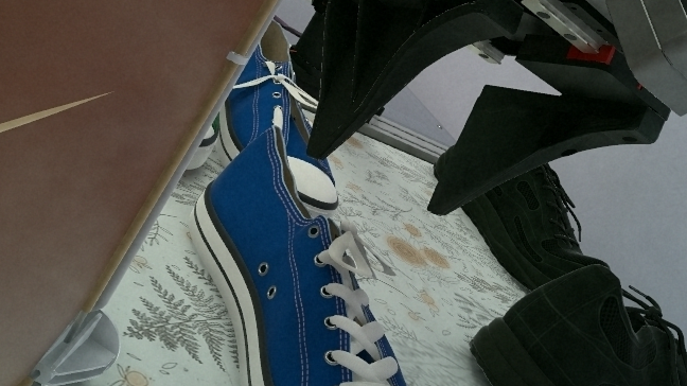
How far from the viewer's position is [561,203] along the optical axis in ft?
2.521

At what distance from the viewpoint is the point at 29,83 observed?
122 mm

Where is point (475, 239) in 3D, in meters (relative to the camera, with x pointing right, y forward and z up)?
(0.137, 0.760, -0.048)

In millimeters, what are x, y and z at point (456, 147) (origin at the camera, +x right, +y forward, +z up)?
(63, 406, 25)

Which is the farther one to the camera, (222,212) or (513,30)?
(222,212)

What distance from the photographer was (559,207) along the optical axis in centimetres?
76.6

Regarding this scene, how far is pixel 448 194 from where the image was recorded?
0.397m

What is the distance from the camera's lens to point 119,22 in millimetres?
140

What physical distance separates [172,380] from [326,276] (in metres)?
0.089

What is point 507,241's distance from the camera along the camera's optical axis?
2.427 feet

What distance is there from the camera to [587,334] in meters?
0.467

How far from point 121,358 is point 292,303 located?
0.275 feet

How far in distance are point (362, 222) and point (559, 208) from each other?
244 millimetres

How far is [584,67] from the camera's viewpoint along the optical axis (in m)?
0.313

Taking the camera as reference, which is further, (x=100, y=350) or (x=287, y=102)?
(x=287, y=102)

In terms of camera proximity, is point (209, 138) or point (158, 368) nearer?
point (158, 368)

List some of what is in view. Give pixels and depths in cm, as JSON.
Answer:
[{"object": "blue shoe", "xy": [300, 319], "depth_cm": 35.0}, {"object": "black shoe", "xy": [555, 365], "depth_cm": 47.4}]

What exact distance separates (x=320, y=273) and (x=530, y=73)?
2.391 ft
